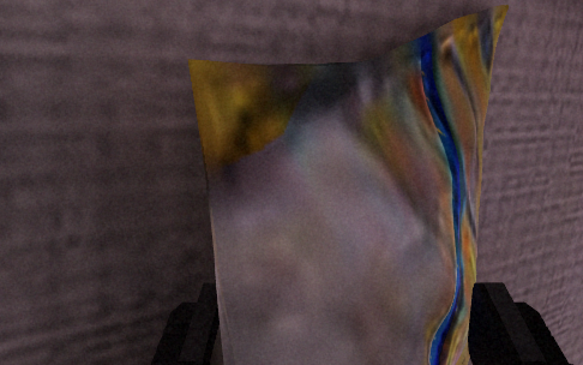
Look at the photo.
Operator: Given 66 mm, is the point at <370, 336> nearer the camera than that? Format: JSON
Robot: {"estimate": false}
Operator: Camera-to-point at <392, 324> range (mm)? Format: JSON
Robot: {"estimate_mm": 161}
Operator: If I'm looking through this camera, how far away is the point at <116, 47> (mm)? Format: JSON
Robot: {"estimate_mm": 156}
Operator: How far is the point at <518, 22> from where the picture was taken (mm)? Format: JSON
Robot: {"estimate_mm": 260}
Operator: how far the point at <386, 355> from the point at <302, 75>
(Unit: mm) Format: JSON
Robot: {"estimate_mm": 70}
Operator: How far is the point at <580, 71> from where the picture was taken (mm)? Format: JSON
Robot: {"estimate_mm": 302}
